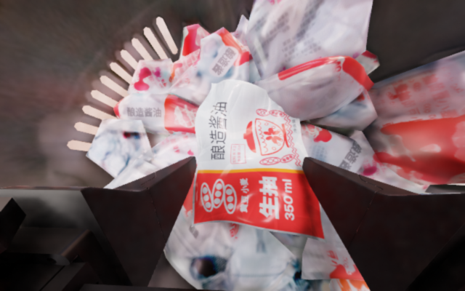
Is the point at (x=211, y=161) sitting left or right of the fingertips? Reply in plain English.
The answer is left.

How far left or right, up or down, and forward or back must the fingertips move to reach the point at (x=383, y=81)? Reply in plain English.
Go 0.146 metres to the right, 0.062 metres up and 0.071 metres forward.

What lateral offset separates the point at (x=136, y=20) from the gripper's fingertips? Reply in plain English.
Roughly 0.141 metres to the left.

how far is the point at (x=211, y=161) in front of gripper along the direction its pointing
Reply in plain English.
Roughly 0.015 metres ahead of the tips.

Robot, how far up or down in your own frame do you need to shift to line up with the point at (x=136, y=20)? Reply in plain English.
0.136 metres up in the wrist view.

What's the camera's distance to the point at (x=136, y=20)? Reply in plain English.
About 0.175 metres from the camera.

